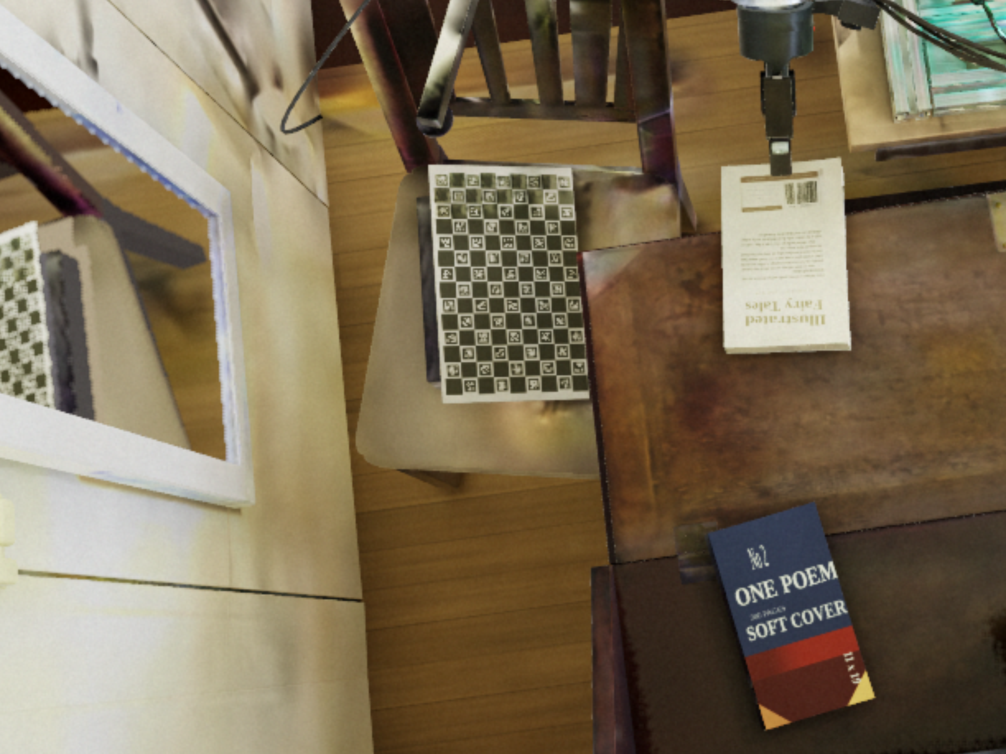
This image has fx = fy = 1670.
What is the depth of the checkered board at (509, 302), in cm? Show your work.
Real span ≈ 29.0 cm
Opposite edges: (501, 166), (515, 401)
Span in pixels = √((515 − 501)² + (401 − 166)²) = 235 px
Distance from the camera = focal length × real span / span in pixels = 1670 × 29.0 / 235 = 206.1 cm
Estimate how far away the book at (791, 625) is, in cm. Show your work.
Real span ≈ 19.0 cm
Opposite edges: (760, 518), (818, 714)
Span in pixels = √((818 − 760)² + (714 − 518)²) = 204 px
Distance from the camera = focal length × real span / span in pixels = 1670 × 19.0 / 204 = 155.5 cm
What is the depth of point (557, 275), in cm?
203.9
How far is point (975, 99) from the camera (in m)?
1.741
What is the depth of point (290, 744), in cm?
201.6
